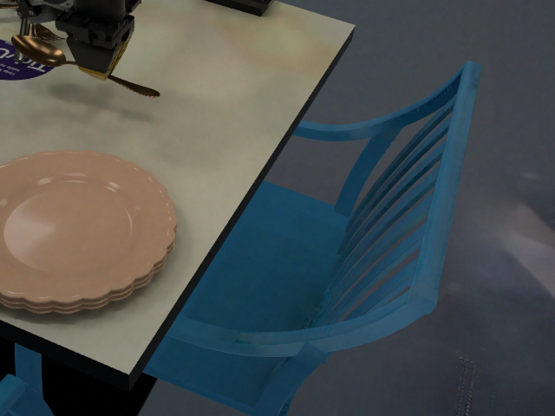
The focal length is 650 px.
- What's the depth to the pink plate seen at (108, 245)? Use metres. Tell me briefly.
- 0.677 m.
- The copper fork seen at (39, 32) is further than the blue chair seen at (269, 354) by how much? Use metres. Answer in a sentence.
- It's 0.206 m farther away.
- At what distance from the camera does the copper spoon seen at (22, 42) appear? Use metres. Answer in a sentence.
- It's roughly 0.841 m from the lens.
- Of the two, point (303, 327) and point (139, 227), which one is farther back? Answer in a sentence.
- It's point (303, 327).
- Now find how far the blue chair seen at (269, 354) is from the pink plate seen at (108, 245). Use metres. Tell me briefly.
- Straight line: 0.234 m.
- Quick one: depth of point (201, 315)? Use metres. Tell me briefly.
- Maybe 1.003 m.
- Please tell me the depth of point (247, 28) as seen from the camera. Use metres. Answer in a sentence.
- I'd estimate 1.093 m.
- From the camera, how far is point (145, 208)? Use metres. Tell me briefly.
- Looks like 0.714 m.
